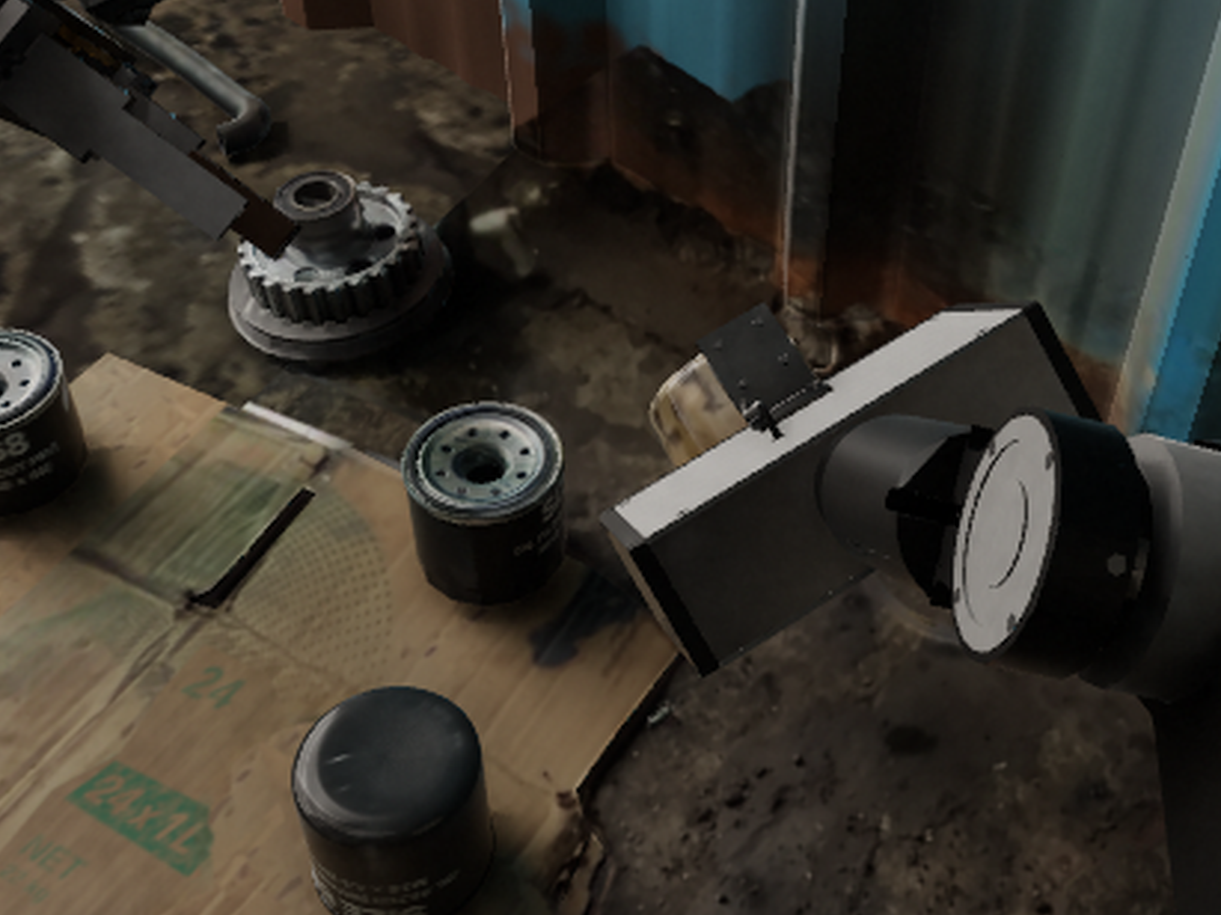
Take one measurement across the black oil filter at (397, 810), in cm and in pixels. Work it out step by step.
True size ≈ 6.4 cm
Endpoints: (303, 834), (487, 788)
Apparent size = √((487 - 303)² + (834 - 788)²) = 190 px
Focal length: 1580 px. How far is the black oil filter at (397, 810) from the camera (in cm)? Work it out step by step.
Distance = focal length · true size / apparent size = 1580 · 6.4 / 190 = 53.2 cm
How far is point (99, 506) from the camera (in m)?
0.71
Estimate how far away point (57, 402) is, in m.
0.69
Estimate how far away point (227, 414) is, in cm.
76.2
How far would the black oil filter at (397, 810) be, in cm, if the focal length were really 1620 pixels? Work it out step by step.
Distance = focal length · true size / apparent size = 1620 · 6.4 / 190 = 54.6 cm
